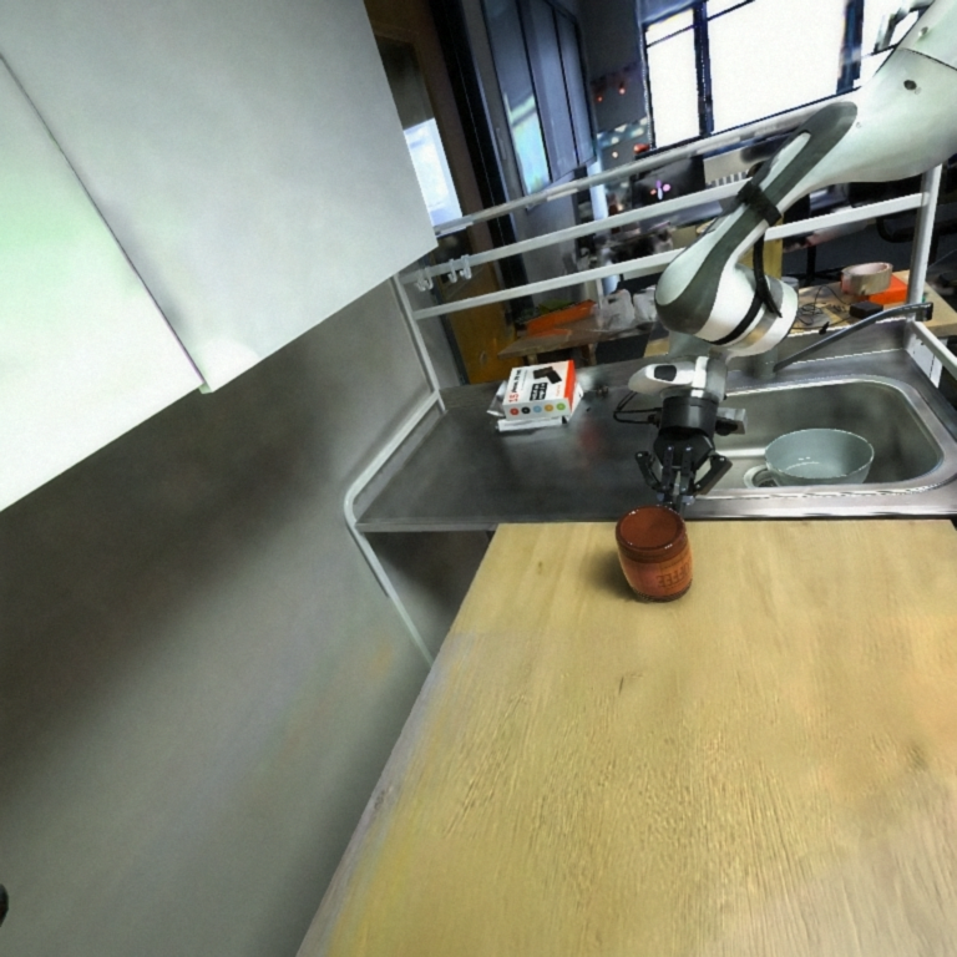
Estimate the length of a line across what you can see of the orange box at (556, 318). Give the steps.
Physical span ≈ 33.5 cm
Edges: (517, 330), (597, 306)
Span in pixels = √((597 − 517)² + (330 − 306)²) = 84 px
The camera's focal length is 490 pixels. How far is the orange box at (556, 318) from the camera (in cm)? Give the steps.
Depth = focal length × physical span / span in pixels = 490 × 33.5 / 84 = 195.4 cm
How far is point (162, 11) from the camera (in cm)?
44.9
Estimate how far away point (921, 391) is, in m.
0.885
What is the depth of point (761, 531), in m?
0.722
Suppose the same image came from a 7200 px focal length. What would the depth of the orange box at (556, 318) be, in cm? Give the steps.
Depth = focal length × physical span / span in pixels = 7200 × 33.5 / 84 = 2871.4 cm
